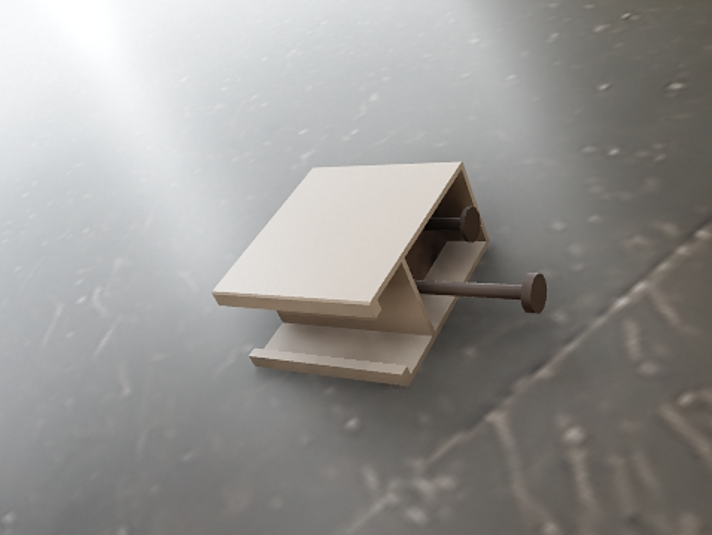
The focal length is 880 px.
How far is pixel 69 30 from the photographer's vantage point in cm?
45.5

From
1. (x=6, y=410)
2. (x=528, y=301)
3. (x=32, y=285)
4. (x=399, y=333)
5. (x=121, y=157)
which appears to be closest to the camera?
(x=528, y=301)

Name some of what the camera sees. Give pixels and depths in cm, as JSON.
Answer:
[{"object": "small beige bracket", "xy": [344, 233], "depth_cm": 16.6}]

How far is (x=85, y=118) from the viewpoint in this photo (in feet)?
1.103

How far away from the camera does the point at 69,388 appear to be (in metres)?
0.196

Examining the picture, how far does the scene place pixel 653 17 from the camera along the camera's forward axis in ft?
0.766

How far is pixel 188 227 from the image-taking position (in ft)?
0.774

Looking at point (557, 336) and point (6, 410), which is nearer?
point (557, 336)

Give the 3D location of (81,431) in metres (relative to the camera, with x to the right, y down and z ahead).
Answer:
(-0.057, 0.034, 0.182)

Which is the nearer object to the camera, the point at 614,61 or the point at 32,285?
the point at 614,61

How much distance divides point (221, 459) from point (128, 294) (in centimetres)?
7.3

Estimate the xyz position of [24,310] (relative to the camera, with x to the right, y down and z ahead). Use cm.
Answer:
(-8.8, 1.1, 23.3)

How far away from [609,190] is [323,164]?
0.082 meters

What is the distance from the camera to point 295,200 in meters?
0.183

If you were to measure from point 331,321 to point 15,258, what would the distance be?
0.129 m

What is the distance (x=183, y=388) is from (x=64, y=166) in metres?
0.152

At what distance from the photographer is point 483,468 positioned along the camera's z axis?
0.137 m

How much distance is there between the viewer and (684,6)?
23.2cm
